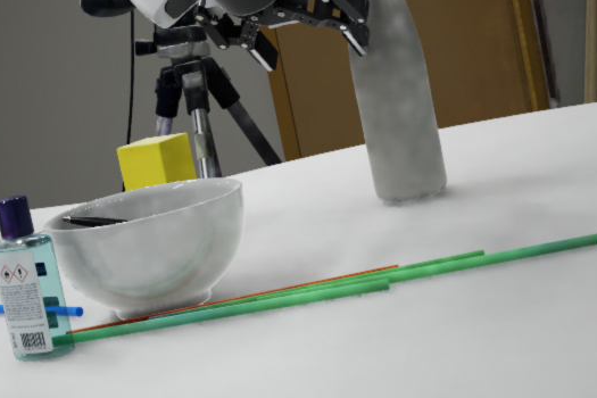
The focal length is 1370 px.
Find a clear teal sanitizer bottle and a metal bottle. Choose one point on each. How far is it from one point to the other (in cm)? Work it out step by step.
Clear teal sanitizer bottle: pixel (46, 313), depth: about 95.2 cm
Metal bottle: pixel (395, 67), depth: about 126.3 cm
Gap in the image plane: about 32.4 cm
Depth gap = 126.3 - 95.2 = 31.1 cm
Total distance = sqrt(gap in the image plane^2 + depth gap^2) = sqrt(32.4^2 + 31.1^2) = 44.9 cm
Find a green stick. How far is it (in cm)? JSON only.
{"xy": [415, 275], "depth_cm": 97.4}
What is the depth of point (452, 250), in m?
1.044
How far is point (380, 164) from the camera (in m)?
1.284
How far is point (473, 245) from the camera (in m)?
1.049
